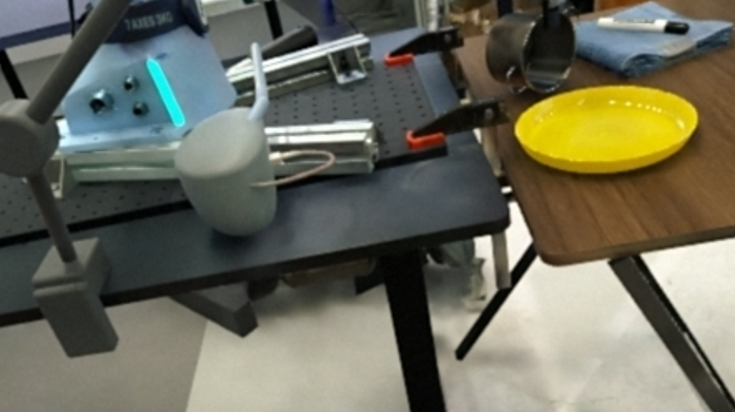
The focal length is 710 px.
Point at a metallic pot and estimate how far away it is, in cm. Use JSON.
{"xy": [529, 47], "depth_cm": 94.6}
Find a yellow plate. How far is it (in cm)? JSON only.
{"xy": [654, 132], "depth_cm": 76.4}
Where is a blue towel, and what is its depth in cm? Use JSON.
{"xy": [624, 53], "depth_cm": 89.5}
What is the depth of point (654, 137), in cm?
75.5
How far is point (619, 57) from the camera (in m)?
0.90
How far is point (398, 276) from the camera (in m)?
0.98
